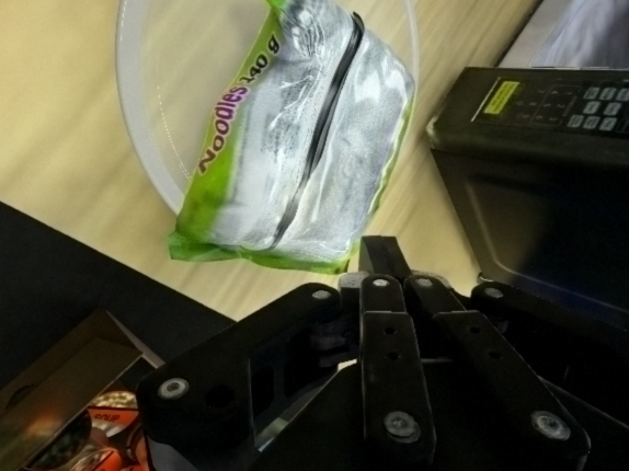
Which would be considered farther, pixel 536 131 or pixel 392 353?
pixel 536 131

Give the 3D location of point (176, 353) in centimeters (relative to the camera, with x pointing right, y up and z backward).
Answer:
(-36.1, -30.9, -111.2)

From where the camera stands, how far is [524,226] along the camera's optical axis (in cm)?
42.4

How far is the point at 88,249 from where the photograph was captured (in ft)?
2.914

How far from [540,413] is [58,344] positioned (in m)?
1.023

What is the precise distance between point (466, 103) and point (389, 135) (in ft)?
0.455

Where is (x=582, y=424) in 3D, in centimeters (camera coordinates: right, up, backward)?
(5.1, -3.6, -7.8)

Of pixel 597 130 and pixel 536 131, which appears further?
pixel 536 131

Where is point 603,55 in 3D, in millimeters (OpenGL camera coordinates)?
(408, 255, -594)

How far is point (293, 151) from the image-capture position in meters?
0.237

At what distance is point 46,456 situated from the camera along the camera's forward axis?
785 millimetres

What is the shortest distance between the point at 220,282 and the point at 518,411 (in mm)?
256

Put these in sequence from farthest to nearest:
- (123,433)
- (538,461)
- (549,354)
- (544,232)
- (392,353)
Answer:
(123,433)
(544,232)
(549,354)
(392,353)
(538,461)

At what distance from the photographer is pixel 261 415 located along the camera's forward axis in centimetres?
10.4

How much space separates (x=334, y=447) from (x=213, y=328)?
1.153 meters

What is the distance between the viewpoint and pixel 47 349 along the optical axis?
0.891 meters

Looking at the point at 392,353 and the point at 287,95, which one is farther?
the point at 287,95

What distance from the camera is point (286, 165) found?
0.237 m

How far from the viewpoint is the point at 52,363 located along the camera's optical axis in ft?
2.813

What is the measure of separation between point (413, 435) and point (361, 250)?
0.101 metres

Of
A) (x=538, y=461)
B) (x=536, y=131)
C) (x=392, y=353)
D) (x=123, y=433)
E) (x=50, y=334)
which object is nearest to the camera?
(x=538, y=461)

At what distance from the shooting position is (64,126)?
0.707 ft

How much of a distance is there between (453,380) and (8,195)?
22.0 centimetres
